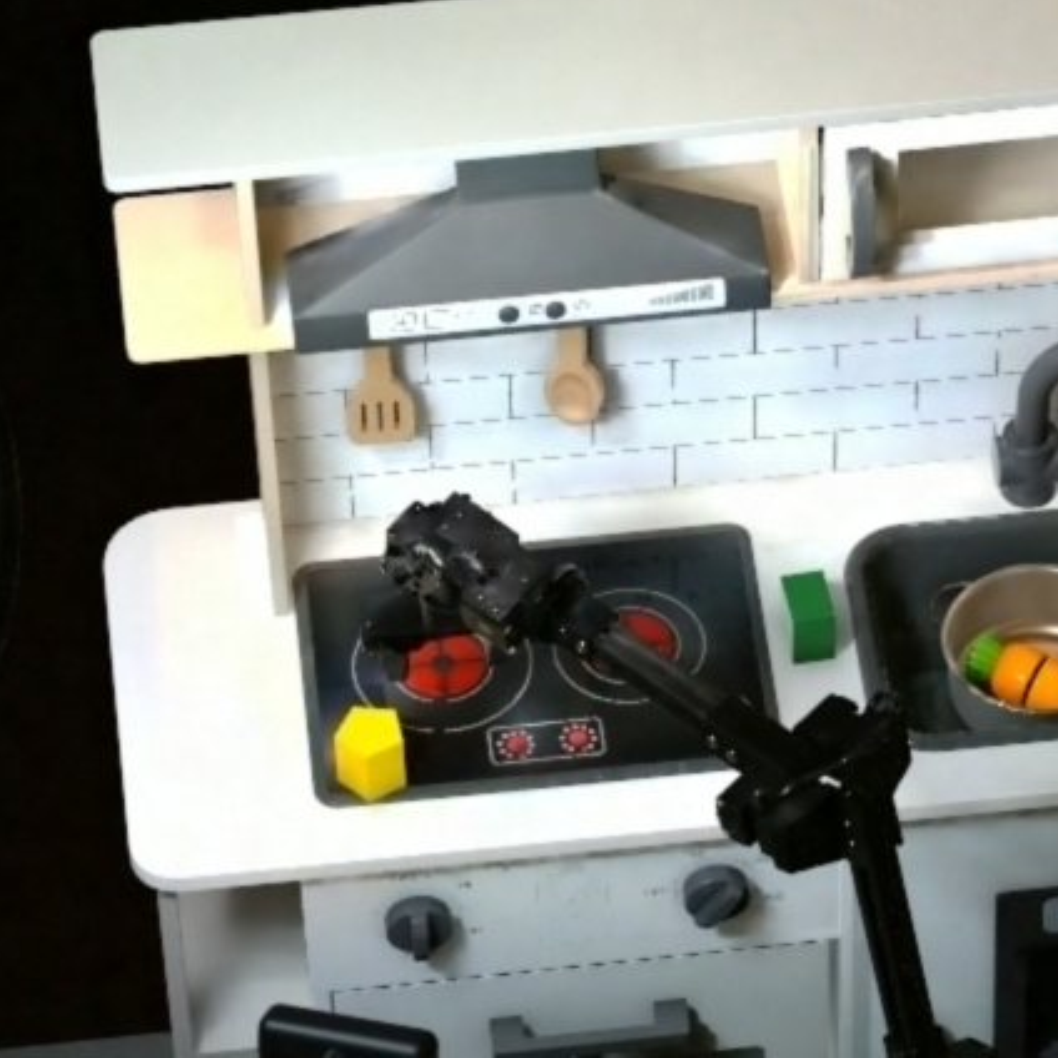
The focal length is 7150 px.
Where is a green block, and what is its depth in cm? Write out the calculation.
Position in the image: (807, 620)
Edge pixels: (802, 574), (814, 660)
Size in pixels = √((814 − 802)² + (660 − 574)²) = 87 px
Real size ≈ 5.2 cm
Distance = focal length × real size / size in pixels = 7150 × 5.2 / 87 = 427.4 cm
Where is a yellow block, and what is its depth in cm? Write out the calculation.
Position in the image: (370, 754)
Edge pixels: (366, 708), (373, 800)
Size in pixels = √((373 − 366)² + (800 − 708)²) = 92 px
Real size ≈ 5.4 cm
Distance = focal length × real size / size in pixels = 7150 × 5.4 / 92 = 419.7 cm
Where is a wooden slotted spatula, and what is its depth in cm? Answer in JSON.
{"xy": [363, 393], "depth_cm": 421.4}
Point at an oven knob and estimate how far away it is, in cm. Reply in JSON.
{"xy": [717, 894], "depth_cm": 419.7}
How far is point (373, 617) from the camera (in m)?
4.07
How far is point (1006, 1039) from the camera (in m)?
4.34
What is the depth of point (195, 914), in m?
4.36
